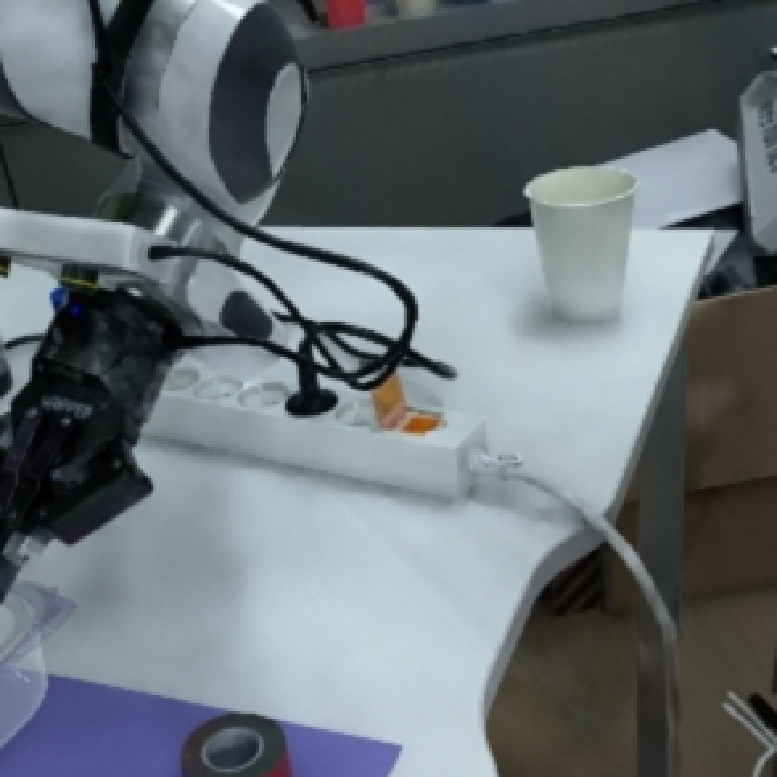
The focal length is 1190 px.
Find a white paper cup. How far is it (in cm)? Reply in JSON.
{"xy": [574, 212], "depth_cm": 91.8}
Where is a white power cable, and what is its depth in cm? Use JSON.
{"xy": [672, 632], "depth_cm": 73.2}
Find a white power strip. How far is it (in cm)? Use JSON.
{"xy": [397, 440], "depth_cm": 78.8}
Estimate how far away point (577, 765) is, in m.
1.553
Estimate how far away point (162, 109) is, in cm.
58.5
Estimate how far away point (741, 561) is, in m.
1.767
